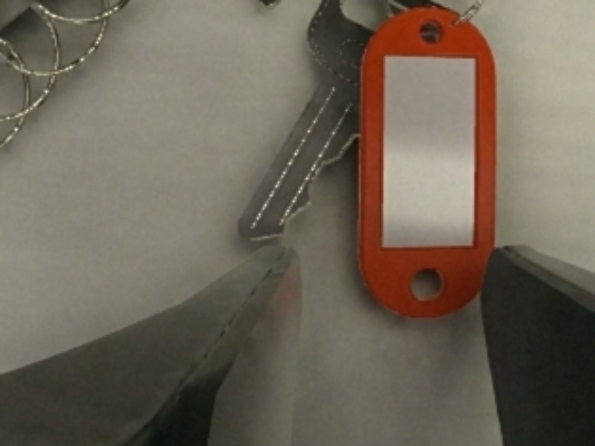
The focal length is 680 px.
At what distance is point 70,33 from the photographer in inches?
4.60

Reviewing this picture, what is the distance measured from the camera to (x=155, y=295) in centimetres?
11.4

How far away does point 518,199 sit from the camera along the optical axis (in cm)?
11.0

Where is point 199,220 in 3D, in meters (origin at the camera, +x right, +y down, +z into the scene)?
(-0.016, 0.000, 0.114)

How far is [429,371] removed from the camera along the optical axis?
0.11 meters

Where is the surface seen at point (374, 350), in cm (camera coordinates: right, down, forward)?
(1.2, 2.1, 11.1)

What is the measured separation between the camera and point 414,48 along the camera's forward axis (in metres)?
0.10

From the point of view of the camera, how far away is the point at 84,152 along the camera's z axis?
0.12 m

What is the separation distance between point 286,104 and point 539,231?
0.157 feet

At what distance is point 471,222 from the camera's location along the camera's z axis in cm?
10.6

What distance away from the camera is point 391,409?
11.1 centimetres

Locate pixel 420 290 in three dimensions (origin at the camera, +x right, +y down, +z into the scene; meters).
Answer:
(0.020, 0.011, 0.111)

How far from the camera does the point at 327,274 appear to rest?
11.2 cm
